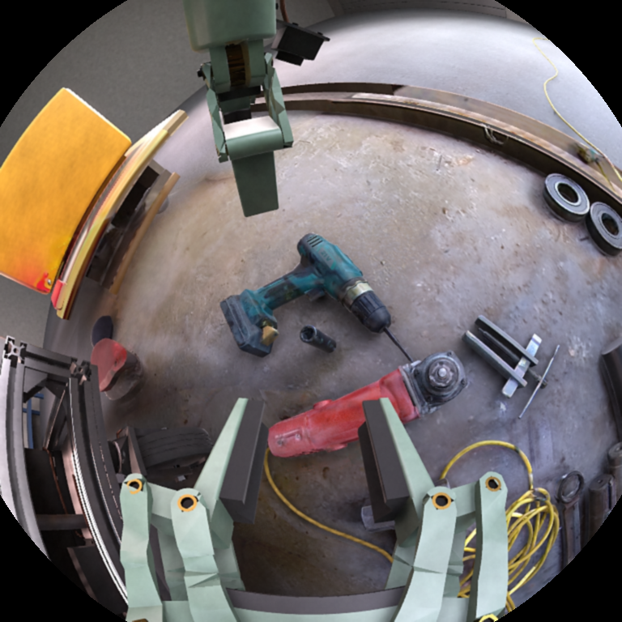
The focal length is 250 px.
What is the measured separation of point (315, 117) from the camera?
0.60 m

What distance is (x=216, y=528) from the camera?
1.97 inches

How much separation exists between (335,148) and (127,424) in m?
0.68

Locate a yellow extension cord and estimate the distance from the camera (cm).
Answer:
[530,480], 17.4 cm

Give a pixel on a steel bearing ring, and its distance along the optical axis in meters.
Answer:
[571,209], 0.221 meters

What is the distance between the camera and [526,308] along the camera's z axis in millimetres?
252

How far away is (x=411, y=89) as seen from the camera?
43.6 centimetres

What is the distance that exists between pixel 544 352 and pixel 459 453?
0.17 meters

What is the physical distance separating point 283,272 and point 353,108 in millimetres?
516

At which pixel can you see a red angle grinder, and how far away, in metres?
[304,432], 0.274 metres

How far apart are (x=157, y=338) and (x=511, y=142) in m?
0.91

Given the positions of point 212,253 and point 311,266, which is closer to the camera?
point 311,266

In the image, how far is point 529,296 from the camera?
25.4 cm

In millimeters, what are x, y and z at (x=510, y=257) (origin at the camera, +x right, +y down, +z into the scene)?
(296, -79, 280)

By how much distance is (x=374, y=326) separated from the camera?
300 mm

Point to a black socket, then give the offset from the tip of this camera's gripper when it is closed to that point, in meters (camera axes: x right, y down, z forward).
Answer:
(325, 347), offset (0.019, -0.001, 0.218)

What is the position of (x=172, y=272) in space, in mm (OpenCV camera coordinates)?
(-384, -106, 609)

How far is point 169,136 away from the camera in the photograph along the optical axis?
28.6cm

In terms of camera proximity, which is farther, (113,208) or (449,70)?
(449,70)

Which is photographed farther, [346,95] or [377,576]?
[346,95]

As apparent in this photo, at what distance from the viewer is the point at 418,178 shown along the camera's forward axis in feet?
1.26

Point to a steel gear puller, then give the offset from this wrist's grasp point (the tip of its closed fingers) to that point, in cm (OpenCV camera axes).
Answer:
[497,363], offset (22.2, 1.3, 12.6)

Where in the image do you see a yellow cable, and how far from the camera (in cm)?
(347, 537), 24.4 cm
